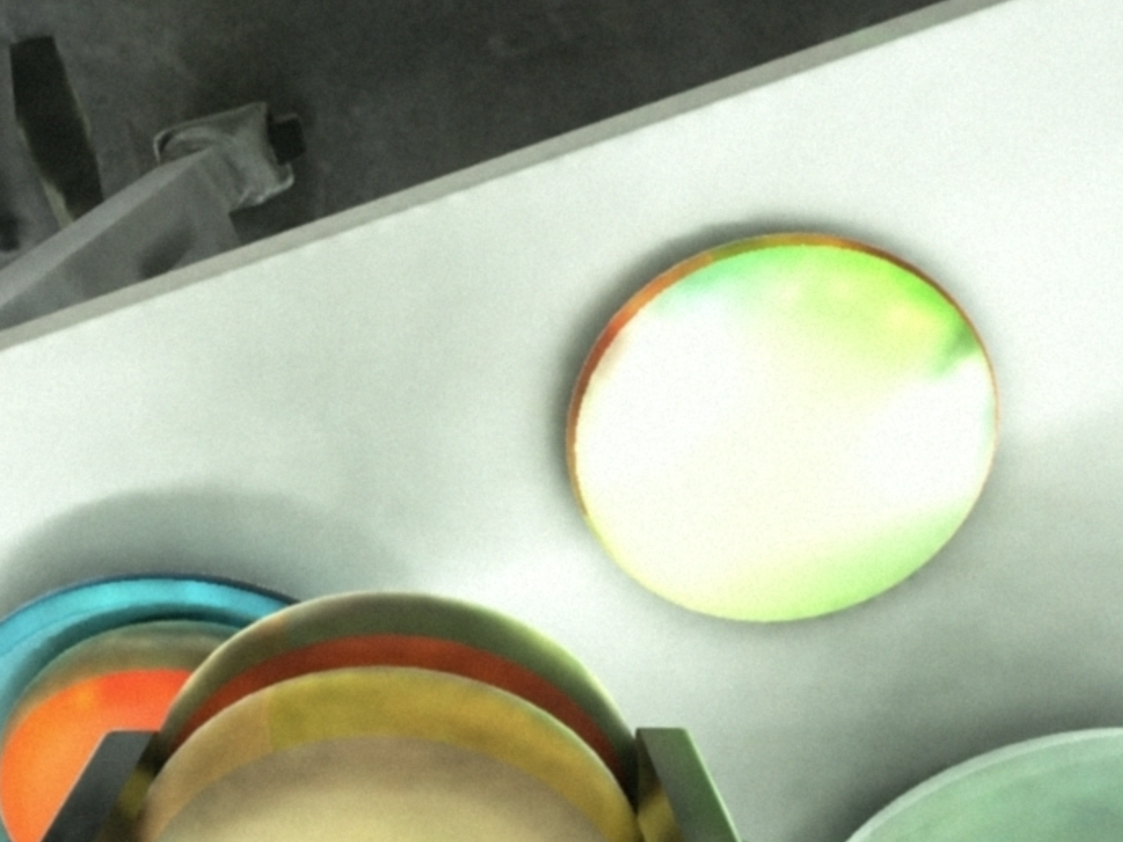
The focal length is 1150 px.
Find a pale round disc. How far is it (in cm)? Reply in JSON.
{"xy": [686, 465], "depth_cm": 19.5}
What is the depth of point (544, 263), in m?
0.190
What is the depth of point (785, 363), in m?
0.187
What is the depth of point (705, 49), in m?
0.904
